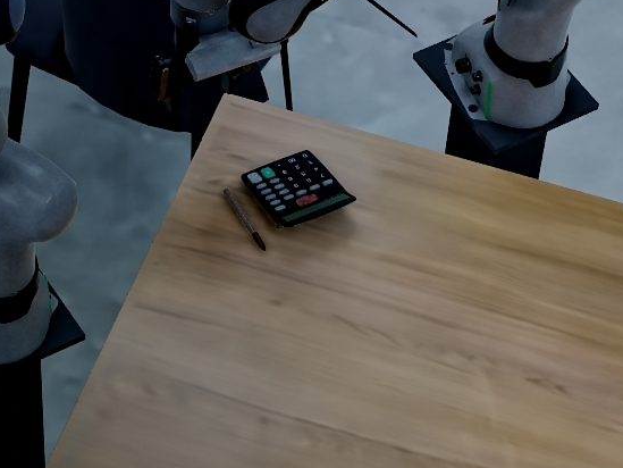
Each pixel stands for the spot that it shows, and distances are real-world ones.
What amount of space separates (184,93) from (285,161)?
41.4 cm

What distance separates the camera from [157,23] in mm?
4124

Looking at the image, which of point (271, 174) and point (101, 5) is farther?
point (101, 5)

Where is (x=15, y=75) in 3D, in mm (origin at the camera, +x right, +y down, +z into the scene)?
(-511, -273, 4542)

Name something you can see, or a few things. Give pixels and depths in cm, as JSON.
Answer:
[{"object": "pen", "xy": [228, 194], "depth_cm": 388.9}, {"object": "black calculator", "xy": [284, 201], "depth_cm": 386.5}]

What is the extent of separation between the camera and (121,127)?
4991mm

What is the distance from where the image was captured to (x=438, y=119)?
5.049 m

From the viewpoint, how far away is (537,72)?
3.924m

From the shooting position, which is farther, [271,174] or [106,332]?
[106,332]

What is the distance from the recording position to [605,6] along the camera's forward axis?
5.269m

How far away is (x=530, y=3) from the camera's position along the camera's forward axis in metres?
3.850

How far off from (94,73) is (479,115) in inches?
27.84

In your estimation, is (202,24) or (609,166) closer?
(202,24)

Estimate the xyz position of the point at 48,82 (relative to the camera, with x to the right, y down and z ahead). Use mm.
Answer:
(-505, -291, 5055)

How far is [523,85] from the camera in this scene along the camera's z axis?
3.951 metres

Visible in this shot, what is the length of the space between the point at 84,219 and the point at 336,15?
2.364ft

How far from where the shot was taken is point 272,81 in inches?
200.36

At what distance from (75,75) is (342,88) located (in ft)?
2.618
